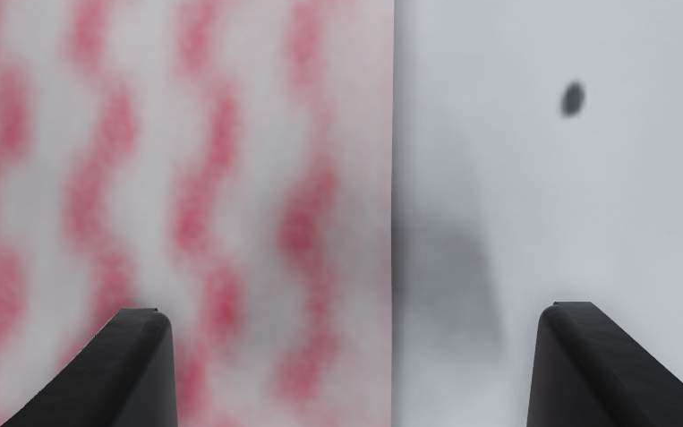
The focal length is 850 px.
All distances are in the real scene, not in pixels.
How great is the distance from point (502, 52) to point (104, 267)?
62mm

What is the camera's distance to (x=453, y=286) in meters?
0.119

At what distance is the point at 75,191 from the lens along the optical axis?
0.115 meters

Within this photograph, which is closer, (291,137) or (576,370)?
(576,370)

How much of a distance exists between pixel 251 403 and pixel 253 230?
24mm

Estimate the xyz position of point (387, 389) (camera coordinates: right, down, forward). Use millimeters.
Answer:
(6, 24, 118)

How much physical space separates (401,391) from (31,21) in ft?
0.234

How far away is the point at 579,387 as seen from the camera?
8.3 centimetres

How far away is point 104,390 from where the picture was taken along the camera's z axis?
8.0cm

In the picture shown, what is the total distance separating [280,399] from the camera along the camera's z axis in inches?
4.61

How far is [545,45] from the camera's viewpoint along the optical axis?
0.117 meters

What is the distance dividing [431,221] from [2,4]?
0.065 metres

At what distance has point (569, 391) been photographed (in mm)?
86

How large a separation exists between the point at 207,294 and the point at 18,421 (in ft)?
0.141

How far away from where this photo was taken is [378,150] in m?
0.114

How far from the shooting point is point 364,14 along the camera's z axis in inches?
4.47

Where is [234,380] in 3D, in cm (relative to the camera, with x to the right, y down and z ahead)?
(-1.5, 2.3, 11.7)

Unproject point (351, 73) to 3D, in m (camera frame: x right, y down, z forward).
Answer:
(0.001, -0.019, 0.114)

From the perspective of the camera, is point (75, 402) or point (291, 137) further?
point (291, 137)

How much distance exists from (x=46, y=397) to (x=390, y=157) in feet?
0.180

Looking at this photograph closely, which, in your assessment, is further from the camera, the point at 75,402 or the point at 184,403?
the point at 184,403
